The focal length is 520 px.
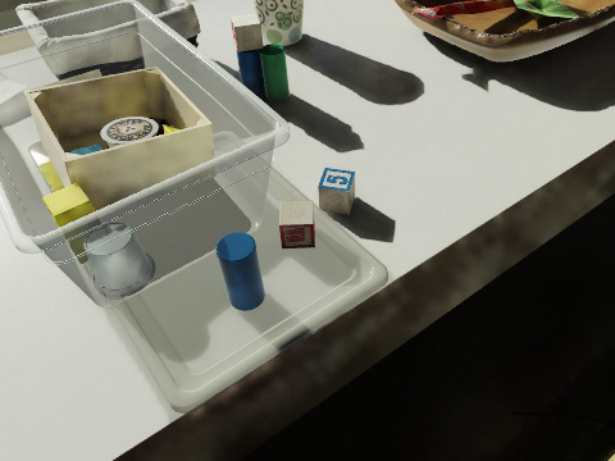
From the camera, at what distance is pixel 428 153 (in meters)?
0.549

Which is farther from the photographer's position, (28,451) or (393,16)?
(393,16)

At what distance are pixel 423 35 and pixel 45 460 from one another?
0.683 metres

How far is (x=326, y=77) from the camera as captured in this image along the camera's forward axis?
0.673 meters

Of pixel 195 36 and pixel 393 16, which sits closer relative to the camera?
pixel 195 36

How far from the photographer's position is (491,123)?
582 mm

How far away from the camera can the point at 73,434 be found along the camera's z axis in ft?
1.161

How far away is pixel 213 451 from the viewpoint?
0.412 m

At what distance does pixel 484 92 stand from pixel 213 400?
0.484m

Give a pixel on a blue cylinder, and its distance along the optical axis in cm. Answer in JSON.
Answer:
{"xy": [240, 249], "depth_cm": 37.9}

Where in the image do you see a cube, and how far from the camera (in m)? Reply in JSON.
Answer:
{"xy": [241, 26], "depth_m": 0.583}

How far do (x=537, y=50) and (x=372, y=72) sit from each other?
21.3cm

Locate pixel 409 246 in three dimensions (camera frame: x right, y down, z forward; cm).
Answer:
(9.1, 1.4, 45.6)

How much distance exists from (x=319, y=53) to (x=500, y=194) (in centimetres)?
35.3

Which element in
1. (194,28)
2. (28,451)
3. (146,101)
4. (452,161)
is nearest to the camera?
(28,451)

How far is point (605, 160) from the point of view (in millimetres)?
566

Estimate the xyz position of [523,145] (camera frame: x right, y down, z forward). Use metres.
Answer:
(0.235, -0.093, 0.550)

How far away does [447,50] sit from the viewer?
710 mm

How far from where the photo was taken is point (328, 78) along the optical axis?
67.0cm
